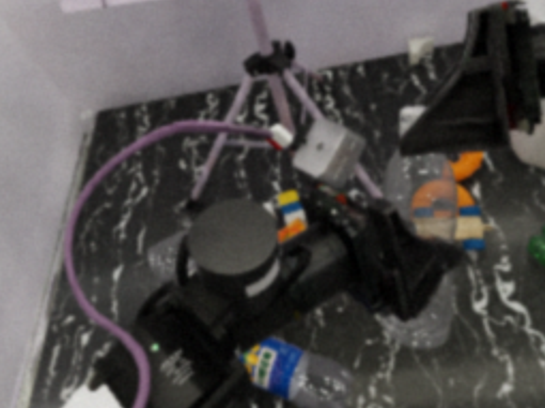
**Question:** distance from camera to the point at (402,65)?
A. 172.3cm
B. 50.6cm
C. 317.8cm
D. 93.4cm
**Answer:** D

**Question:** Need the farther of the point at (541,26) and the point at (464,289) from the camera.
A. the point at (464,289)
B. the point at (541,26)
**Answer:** A

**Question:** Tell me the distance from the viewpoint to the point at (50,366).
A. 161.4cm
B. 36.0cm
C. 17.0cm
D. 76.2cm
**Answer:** D

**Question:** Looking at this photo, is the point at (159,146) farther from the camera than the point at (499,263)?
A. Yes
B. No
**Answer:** A

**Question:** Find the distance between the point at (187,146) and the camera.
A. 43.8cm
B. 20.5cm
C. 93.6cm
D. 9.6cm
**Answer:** C

